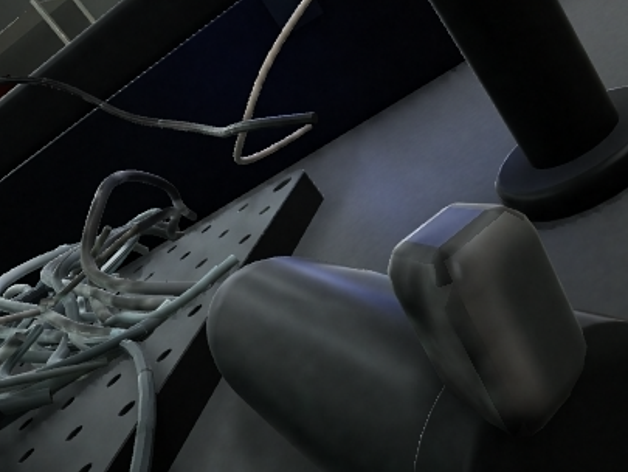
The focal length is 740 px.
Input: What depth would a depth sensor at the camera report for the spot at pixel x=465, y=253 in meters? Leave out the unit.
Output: 0.070
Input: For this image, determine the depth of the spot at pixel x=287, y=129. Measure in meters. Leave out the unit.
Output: 0.451
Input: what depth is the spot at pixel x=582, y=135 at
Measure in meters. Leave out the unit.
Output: 0.185
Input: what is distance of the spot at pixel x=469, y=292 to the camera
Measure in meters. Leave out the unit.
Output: 0.068
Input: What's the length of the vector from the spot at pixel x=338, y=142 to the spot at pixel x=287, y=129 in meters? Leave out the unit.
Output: 0.034
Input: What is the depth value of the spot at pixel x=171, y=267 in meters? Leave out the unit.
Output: 0.358
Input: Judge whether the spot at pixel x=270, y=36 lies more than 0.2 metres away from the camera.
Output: yes
